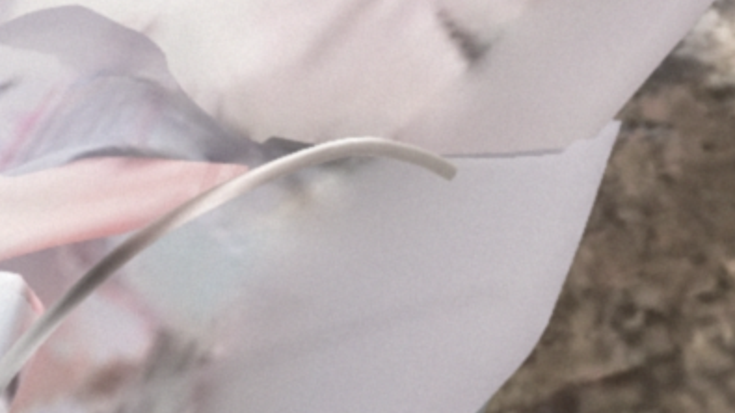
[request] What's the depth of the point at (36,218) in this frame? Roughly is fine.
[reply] 16 inches
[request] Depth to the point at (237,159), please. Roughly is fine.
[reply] 17 inches
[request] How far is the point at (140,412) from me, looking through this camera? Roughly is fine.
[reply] 15 inches
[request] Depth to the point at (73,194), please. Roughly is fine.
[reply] 16 inches
